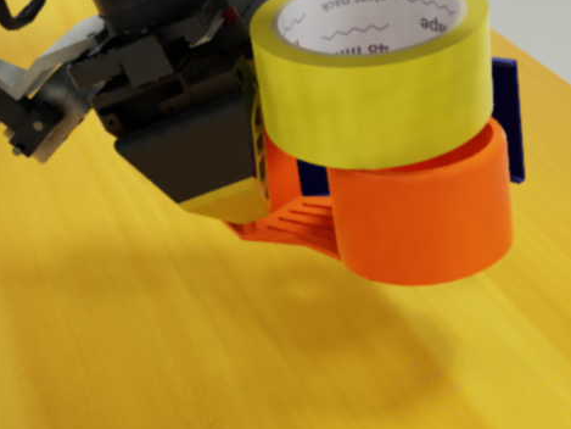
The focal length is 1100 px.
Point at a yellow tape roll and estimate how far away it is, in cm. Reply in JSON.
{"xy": [390, 89], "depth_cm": 41.7}
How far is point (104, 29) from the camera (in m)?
0.465
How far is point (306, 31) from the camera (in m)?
0.486
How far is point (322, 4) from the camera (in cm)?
48.8
